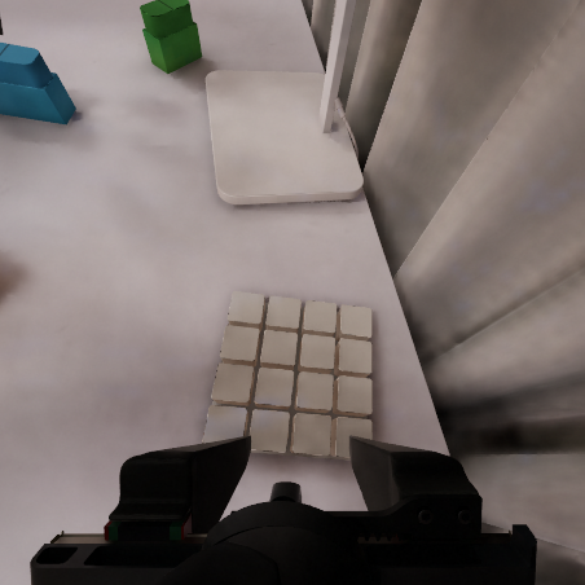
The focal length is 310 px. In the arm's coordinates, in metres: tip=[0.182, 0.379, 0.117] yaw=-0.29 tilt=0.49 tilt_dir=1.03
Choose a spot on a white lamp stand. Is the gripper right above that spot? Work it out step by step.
White lamp stand: at (295, 121)
Where the gripper would land: (295, 439)
Offset right in the image ≈ -0.008 m
Offset up in the image ≈ 0.357 m
Image right, in the arm's axes = (cos(yaw), sin(yaw)) = (cos(-0.29), sin(-0.29)) = (0.958, -0.286)
Image up, in the arm's axes = (-sin(yaw), cos(yaw)) = (0.286, 0.958)
Move = offset right * image right + offset up * image up = -0.008 * (0.958, -0.286) + 0.357 * (0.286, 0.958) = (0.094, 0.344) m
Target = tip + move = (0.182, 0.379) + (0.094, 0.344) = (0.276, 0.723) m
Length of the move = sqrt(0.094^2 + 0.344^2) = 0.357 m
Lined up (within 0.02 m)? 0.357 >= 0.02, so no
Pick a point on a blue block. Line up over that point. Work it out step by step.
Blue block: at (21, 86)
Where the gripper would land: (295, 439)
Offset right in the image ≈ -0.286 m
Offset up in the image ≈ 0.327 m
Image right, in the arm's axes = (cos(yaw), sin(yaw)) = (cos(-0.29), sin(-0.29)) = (0.958, -0.286)
Image up, in the arm's axes = (-sin(yaw), cos(yaw)) = (0.286, 0.958)
Move = offset right * image right + offset up * image up = -0.286 * (0.958, -0.286) + 0.327 * (0.286, 0.958) = (-0.180, 0.395) m
Target = tip + move = (0.182, 0.379) + (-0.180, 0.395) = (0.002, 0.774) m
Length of the move = sqrt((-0.180)^2 + 0.395^2) = 0.434 m
Lined up already (within 0.02 m)? 0.434 >= 0.02, so no
